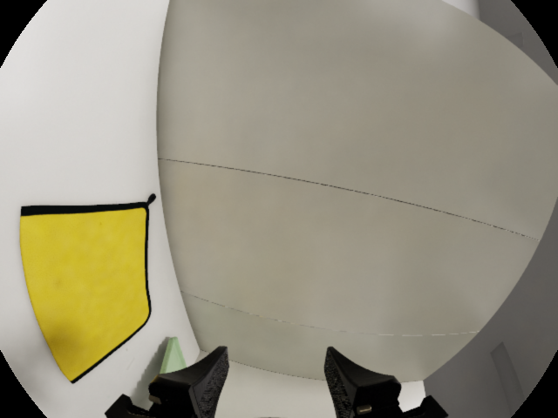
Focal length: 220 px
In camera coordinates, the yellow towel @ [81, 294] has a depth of 0.22 m.
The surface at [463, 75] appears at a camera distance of 0.23 m.
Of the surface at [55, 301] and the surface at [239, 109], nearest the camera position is the surface at [55, 301].
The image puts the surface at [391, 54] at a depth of 0.25 m.
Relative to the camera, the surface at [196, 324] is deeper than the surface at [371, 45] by 0.39 m.
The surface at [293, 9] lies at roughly 0.25 m from the camera.
